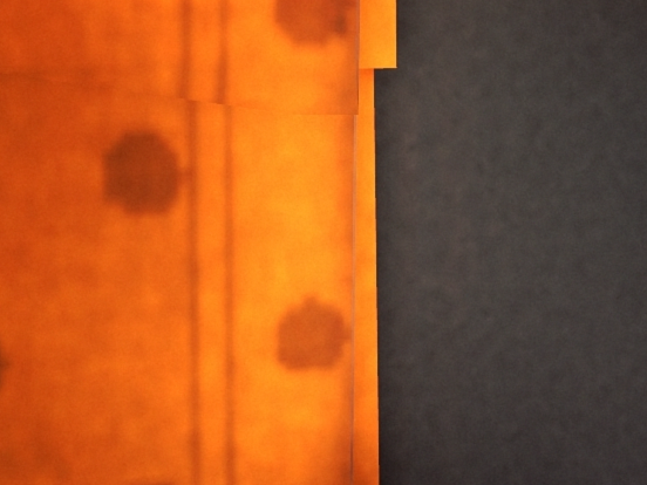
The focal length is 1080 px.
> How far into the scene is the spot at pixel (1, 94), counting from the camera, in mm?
It's about 101 mm away.
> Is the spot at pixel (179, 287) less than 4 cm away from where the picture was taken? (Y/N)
N.
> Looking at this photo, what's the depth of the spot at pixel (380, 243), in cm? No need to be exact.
13 cm, roughly.
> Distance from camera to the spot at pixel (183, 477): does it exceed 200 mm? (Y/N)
N.
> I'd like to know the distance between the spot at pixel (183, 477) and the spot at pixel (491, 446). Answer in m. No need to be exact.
Somewhere around 0.04 m.
